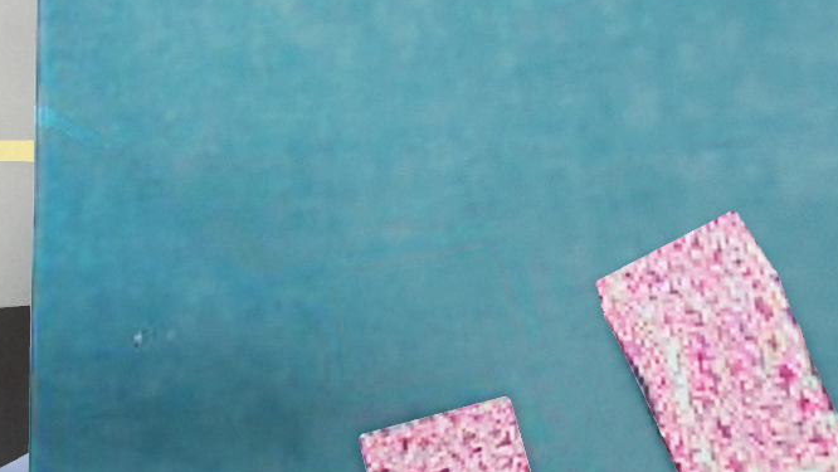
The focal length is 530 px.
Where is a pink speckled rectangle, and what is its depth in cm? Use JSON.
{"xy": [680, 316], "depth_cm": 29.7}
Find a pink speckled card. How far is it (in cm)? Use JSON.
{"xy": [433, 461], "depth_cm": 28.9}
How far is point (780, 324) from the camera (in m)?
0.30
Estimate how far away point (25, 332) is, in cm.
51.3
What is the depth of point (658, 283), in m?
0.30
